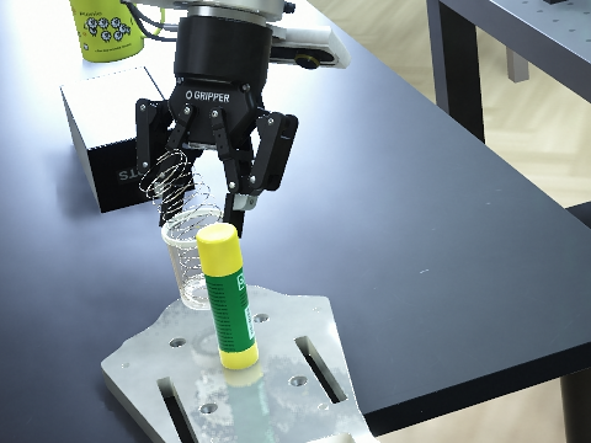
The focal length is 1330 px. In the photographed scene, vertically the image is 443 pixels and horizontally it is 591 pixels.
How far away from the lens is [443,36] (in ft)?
6.979

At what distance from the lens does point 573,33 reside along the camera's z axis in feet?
4.915

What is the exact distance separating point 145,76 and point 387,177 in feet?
1.038

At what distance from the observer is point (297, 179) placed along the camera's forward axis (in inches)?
53.11

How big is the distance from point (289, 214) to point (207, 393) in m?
0.318

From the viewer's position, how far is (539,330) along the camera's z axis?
3.431ft

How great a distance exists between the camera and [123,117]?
137.0 centimetres

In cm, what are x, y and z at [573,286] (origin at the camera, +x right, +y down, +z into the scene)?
(23.0, 5.4, 109.7)

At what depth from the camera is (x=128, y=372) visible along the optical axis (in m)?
1.041

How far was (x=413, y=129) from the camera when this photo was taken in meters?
1.416

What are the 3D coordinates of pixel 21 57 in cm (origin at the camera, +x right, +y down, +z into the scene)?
(-37.2, -22.3, 180.4)

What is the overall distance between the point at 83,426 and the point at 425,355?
0.888 ft

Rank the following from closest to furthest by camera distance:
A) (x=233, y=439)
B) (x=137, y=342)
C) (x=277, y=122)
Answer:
(x=233, y=439), (x=277, y=122), (x=137, y=342)

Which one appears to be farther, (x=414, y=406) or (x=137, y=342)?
(x=137, y=342)

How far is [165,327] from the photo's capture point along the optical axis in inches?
42.98

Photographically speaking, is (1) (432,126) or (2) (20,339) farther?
(1) (432,126)

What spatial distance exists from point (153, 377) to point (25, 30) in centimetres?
100.2
